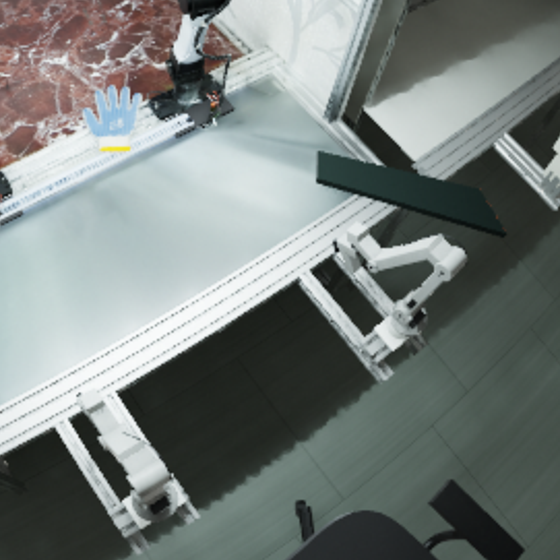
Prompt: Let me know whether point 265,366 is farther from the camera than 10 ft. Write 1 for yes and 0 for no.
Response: 0

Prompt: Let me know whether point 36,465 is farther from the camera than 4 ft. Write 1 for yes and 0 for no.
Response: 1

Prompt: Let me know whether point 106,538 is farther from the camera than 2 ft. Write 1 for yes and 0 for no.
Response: 1

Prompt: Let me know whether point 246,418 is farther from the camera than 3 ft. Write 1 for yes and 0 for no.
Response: 1

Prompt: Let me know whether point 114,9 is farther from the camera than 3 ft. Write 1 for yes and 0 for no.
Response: 1

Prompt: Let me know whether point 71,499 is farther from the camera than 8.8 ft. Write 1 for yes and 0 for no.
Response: 0

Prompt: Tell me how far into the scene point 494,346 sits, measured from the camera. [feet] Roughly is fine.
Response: 7

